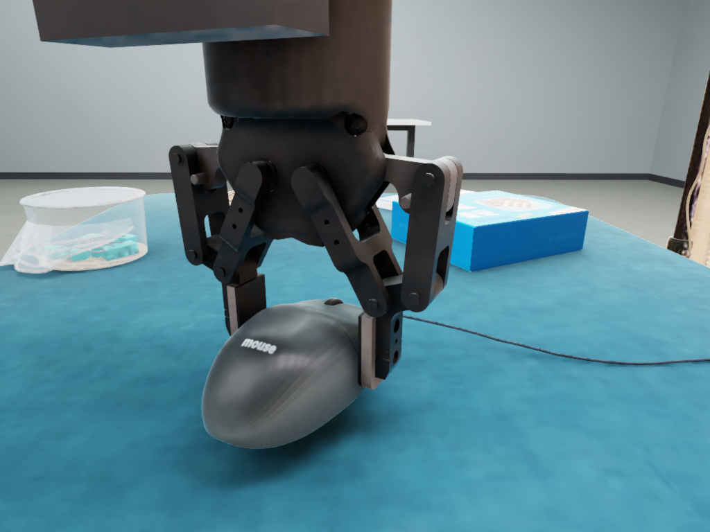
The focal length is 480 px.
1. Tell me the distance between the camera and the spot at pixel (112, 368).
around 29.0 centimeters
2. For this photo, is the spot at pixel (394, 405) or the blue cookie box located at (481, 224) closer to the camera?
the spot at pixel (394, 405)
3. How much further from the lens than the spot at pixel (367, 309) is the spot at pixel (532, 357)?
around 10.4 centimeters
